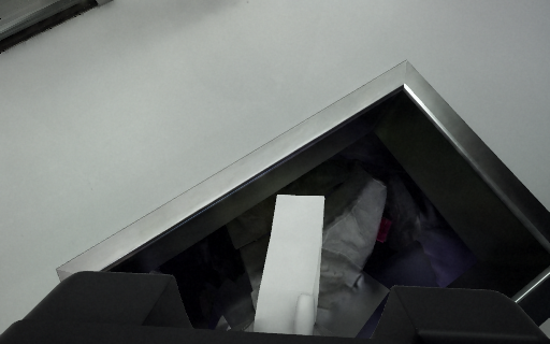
Work out how far the metal napkin holder located at (71, 11) is from the camera's viewpoint. Reply in plain English.
From the viewpoint of this photo, the metal napkin holder located at (71, 11) is 9.6 inches away.
Range to the surface at (473, 176)? Reply in plain English.
The camera depth at the surface at (473, 176) is 8.3 inches.
How far off is the surface at (69, 215) from whoever took this picture? Reply in plain English.
The estimated depth of the surface at (69, 215) from the camera is 7.6 inches.
Is the surface at (248, 1) out past 4 inches from the camera? True or false?
true
Range to the surface at (368, 135)? Reply in plain English.
The camera is separated from the surface at (368, 135) by 17.7 inches.
What distance is there between the surface at (63, 63) and the metal napkin holder located at (71, 11)? Reply in plain English.
The vector from the surface at (63, 63) to the metal napkin holder located at (71, 11) has a length of 2.0 inches.
Q: distance between the surface at (69, 215) and the surface at (24, 47)? Reply in plain English.
The estimated distance from the surface at (24, 47) to the surface at (69, 215) is 6.0 inches.
